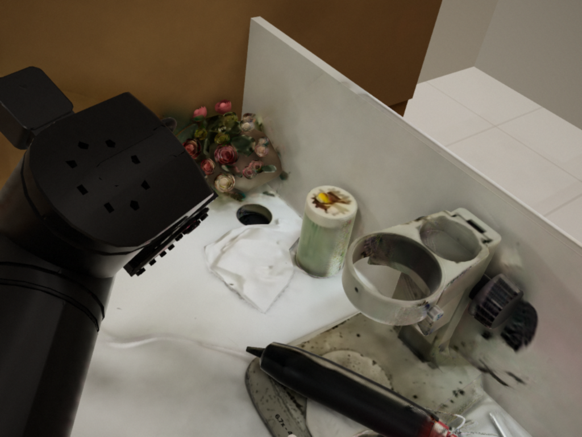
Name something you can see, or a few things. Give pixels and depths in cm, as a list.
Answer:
- white tissue (256, 263): 80.5 cm
- green pillar candle (337, 214): 76.0 cm
- flower bouquet (232, 157): 85.0 cm
- gray double-ring holder (445, 281): 54.3 cm

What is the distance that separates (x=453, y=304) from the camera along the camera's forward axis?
2.074 feet

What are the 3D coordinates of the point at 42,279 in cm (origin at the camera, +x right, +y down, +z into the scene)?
(-12.1, 3.0, 29.3)

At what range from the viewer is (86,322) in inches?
12.02

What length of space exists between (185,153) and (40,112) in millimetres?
163

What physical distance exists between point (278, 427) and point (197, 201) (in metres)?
0.384

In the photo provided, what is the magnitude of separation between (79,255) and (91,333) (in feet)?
0.145

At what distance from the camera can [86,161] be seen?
0.296 m

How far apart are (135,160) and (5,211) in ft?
0.225

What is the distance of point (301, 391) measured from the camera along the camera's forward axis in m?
0.641

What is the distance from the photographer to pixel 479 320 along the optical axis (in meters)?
0.633

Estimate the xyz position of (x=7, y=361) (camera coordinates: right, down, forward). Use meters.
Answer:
(-0.125, 0.063, 0.266)

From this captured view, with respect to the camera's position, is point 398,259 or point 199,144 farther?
point 199,144

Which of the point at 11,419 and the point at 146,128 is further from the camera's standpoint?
the point at 146,128

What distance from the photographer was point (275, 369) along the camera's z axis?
2.118 ft

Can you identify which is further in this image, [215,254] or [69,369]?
[215,254]

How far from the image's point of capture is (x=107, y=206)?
0.296m

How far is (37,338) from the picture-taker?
0.911ft
